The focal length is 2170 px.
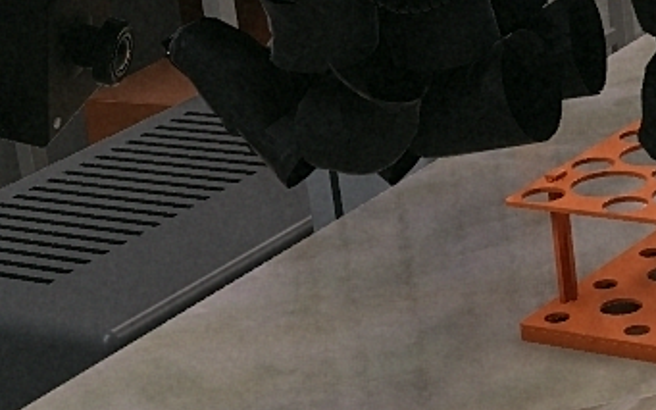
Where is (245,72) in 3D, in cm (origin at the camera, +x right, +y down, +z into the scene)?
(-1.8, -2.9, 47.6)

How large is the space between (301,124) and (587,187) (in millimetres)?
566

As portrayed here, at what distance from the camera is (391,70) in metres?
0.467

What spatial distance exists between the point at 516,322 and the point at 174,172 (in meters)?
0.585

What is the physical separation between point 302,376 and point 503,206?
191 millimetres

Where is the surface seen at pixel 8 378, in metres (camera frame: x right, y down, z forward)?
(-0.182, 0.098, 1.232)

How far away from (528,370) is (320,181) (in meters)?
0.434

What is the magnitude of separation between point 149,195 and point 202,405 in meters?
0.559

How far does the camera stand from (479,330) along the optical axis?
2.866ft

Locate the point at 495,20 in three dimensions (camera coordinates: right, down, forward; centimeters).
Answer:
(3.6, -4.0, 46.5)

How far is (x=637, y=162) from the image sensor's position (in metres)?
1.041

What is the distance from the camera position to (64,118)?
0.527 metres

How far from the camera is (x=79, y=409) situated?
2.805 feet

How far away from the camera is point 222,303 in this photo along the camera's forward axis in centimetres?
94.2

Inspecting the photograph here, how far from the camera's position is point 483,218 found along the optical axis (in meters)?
0.997

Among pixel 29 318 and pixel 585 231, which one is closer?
pixel 585 231

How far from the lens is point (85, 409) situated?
0.854m

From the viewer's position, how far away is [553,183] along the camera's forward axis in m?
0.848

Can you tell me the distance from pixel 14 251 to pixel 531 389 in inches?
22.74
